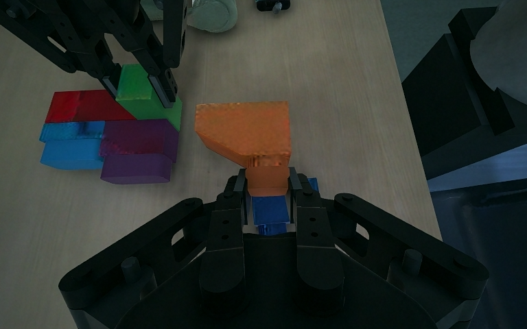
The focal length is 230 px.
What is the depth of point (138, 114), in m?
0.216
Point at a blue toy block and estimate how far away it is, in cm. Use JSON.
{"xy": [66, 141], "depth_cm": 22.1}
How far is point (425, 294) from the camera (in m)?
0.070
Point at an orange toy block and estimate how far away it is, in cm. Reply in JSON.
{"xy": [253, 127], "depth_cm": 14.4}
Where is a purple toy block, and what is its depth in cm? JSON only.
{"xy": [125, 159], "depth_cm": 21.2}
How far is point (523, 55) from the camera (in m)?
0.232
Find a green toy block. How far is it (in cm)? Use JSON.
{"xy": [137, 82], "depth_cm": 19.9}
